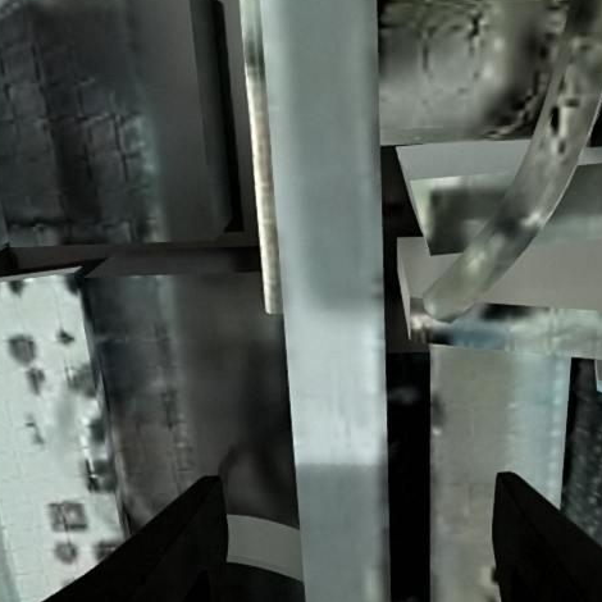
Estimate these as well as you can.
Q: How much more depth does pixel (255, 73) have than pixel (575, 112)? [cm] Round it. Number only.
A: 6
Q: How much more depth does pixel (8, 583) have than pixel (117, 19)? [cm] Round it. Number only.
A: 5
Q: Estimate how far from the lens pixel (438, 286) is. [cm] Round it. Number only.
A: 11
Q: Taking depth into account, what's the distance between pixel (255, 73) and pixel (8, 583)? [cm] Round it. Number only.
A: 16
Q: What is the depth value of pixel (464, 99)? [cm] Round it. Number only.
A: 10
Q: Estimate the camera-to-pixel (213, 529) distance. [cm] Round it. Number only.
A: 11
